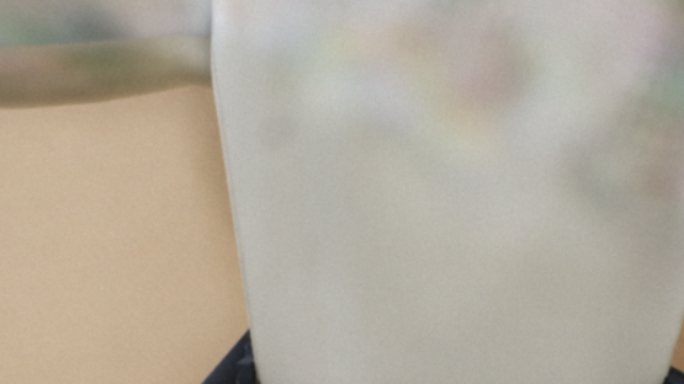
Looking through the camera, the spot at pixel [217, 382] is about 0.070 meters away.
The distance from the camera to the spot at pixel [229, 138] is 0.068 meters.
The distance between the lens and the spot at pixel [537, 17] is 0.067 meters.
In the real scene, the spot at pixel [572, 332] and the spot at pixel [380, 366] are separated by 0.015 meters, point to point.
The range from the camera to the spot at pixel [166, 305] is 0.124 meters.
